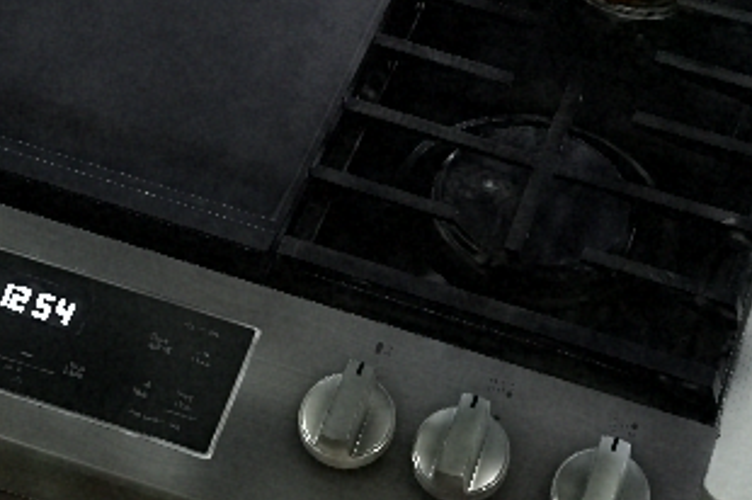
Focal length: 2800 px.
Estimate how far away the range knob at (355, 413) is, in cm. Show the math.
Real span ≈ 5.4 cm
Edge pixels: (306, 448), (387, 392)
Span in pixels = √((387 - 306)² + (448 - 392)²) = 98 px
Depth = focal length × real span / span in pixels = 2800 × 5.4 / 98 = 154.3 cm
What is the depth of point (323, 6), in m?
1.716
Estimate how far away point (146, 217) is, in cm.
156.9
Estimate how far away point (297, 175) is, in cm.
160.7
